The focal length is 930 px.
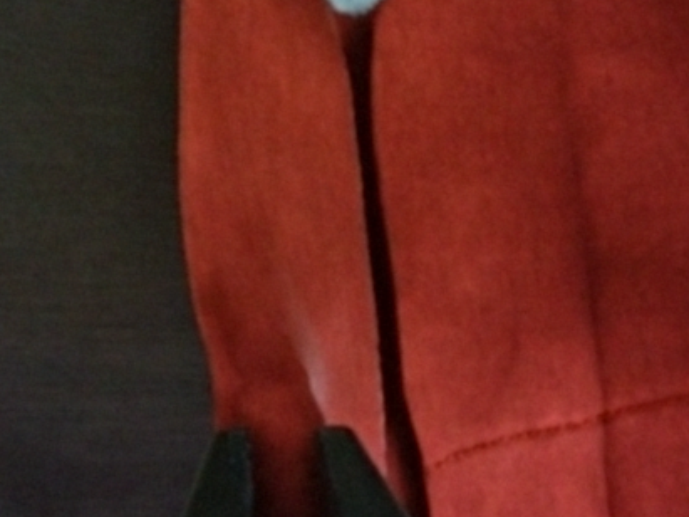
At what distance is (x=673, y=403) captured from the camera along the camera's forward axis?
180 mm

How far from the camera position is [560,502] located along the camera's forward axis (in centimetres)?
17.7

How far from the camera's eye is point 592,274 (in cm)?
18.8

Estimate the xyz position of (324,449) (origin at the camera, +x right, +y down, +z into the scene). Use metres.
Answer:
(-0.002, 0.018, 0.092)

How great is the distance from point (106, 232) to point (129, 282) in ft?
0.034

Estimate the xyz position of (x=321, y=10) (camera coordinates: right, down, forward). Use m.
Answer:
(-0.004, -0.044, 0.161)

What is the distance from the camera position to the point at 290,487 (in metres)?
0.092

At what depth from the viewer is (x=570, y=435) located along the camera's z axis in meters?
0.180

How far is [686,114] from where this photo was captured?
7.49 inches

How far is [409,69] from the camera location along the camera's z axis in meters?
0.176

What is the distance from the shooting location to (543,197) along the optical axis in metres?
0.187

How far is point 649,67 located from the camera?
193 mm

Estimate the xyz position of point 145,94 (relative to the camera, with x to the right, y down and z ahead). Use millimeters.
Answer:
(-40, -32, 178)
